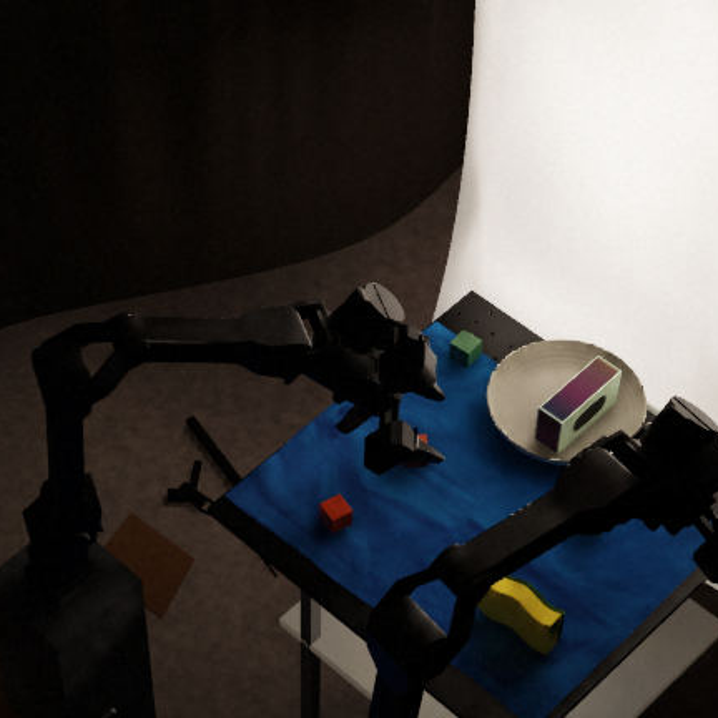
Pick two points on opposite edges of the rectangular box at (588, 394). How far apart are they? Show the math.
Physical size ~ 13.5 cm
Edge pixels: (537, 441), (618, 368)
Apparent size = sqrt((618 - 537)**2 + (441 - 368)**2) = 109 px
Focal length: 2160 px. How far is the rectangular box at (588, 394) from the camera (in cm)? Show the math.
Distance = focal length * physical size / apparent size = 2160 * 13.5 / 109 = 267.5 cm
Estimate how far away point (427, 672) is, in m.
2.082
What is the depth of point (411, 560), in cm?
262.2
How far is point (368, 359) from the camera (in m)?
2.443
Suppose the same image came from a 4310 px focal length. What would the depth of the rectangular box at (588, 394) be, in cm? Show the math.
Distance = focal length * physical size / apparent size = 4310 * 13.5 / 109 = 533.8 cm
